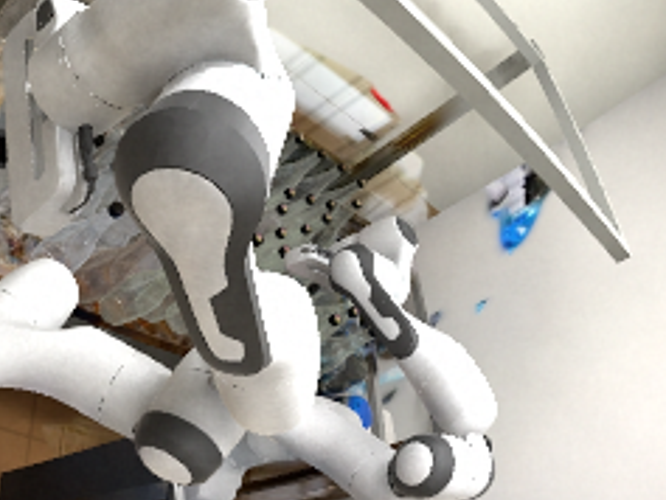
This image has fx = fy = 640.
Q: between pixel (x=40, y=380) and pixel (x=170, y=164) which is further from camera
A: My answer is pixel (x=40, y=380).
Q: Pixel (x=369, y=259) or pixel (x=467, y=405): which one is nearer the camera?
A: Pixel (x=467, y=405) is nearer the lens.
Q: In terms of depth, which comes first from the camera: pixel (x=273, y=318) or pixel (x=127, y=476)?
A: Going with pixel (x=273, y=318).
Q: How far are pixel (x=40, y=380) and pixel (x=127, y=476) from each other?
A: I'd say 796 mm.
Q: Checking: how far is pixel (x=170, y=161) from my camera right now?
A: I'd say 355 mm.
